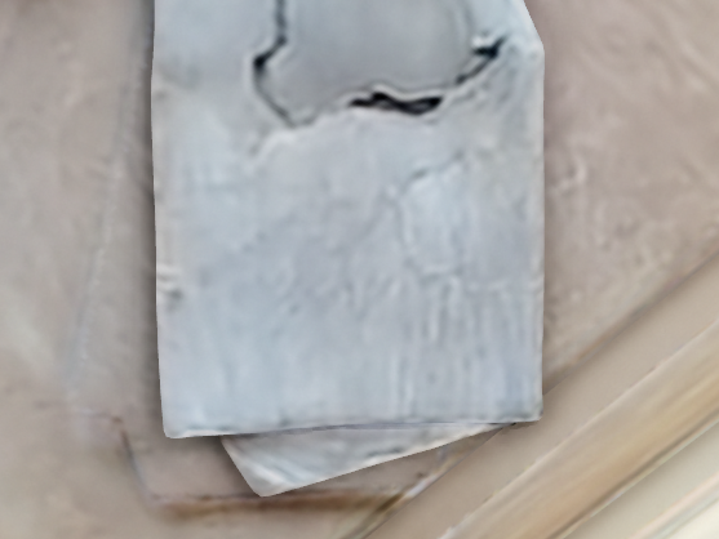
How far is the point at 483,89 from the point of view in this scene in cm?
18.8

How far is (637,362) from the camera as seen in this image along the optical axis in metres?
0.203

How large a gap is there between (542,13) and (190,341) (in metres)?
0.086

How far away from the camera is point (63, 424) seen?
215mm

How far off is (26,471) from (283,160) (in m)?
0.086

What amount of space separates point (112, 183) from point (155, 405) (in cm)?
4.6

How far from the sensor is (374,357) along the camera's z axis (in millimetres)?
206

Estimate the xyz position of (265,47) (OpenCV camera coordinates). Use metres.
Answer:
(-0.016, -0.038, 0.184)

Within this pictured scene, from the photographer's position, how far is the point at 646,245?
0.208 meters

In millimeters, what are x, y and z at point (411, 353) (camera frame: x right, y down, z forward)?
(10, 16, 207)

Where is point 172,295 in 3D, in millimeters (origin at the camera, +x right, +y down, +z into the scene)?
(-34, 5, 197)

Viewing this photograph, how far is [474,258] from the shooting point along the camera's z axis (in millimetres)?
199

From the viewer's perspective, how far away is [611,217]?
20.5 cm

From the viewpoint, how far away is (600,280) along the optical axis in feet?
0.689

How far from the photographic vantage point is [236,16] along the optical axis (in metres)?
0.181

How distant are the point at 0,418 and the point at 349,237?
0.080 m

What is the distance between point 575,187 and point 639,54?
26 mm

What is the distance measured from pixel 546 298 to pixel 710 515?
0.159ft
